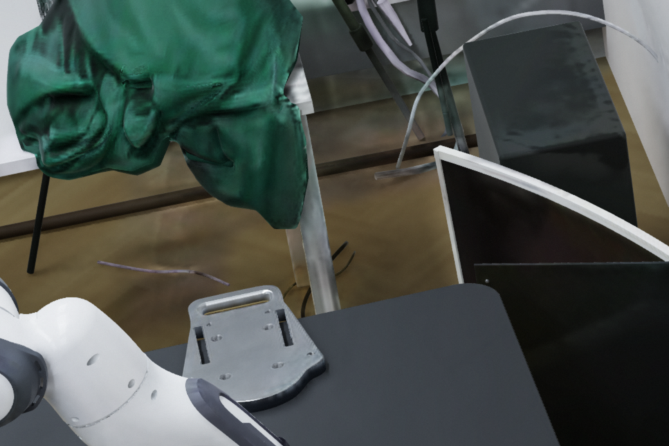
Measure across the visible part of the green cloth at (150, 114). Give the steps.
Physical span ≈ 45.2 cm
Opposite edges: (10, 114), (300, 114)
Span in pixels = 300 - 10 = 290 px
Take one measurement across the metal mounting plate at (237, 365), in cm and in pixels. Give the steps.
Physical span ≈ 17.0 cm
Opposite edges: (184, 365), (309, 337)
Span in pixels = sqrt((309 - 184)^2 + (365 - 337)^2) = 128 px
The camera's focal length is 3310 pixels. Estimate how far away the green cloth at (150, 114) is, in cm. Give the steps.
Distance from the camera = focal length * physical span / span in pixels = 3310 * 45.2 / 290 = 515.9 cm
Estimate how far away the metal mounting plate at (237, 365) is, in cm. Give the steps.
Distance from the camera = focal length * physical span / span in pixels = 3310 * 17.0 / 128 = 439.6 cm
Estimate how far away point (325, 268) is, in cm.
525.3
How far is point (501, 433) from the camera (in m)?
4.131
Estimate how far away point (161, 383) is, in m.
3.458
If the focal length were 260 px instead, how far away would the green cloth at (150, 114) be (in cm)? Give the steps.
Distance from the camera = focal length * physical span / span in pixels = 260 * 45.2 / 290 = 40.5 cm
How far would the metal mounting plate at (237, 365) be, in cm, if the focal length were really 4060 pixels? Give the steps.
Distance from the camera = focal length * physical span / span in pixels = 4060 * 17.0 / 128 = 539.2 cm
